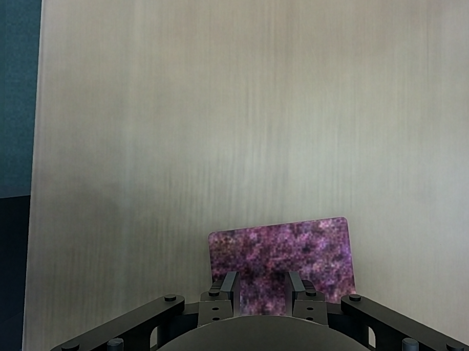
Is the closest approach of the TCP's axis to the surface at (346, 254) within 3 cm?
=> No
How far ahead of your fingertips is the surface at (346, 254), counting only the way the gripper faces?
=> Around 1.6 cm
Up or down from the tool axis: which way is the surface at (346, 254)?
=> Up
